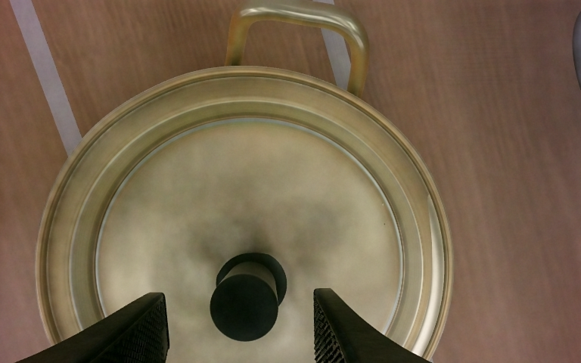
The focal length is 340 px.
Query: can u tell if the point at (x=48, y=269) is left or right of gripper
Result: Left
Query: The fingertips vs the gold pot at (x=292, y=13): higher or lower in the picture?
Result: Lower
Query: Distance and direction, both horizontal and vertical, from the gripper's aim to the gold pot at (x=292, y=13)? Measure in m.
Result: Right 0.017 m; up 0.096 m
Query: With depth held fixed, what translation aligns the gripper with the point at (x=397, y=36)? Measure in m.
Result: Right 0.083 m; up 0.110 m
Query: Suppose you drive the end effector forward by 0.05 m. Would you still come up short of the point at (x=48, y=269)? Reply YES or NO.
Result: NO
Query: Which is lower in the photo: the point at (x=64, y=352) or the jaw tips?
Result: The point at (x=64, y=352)
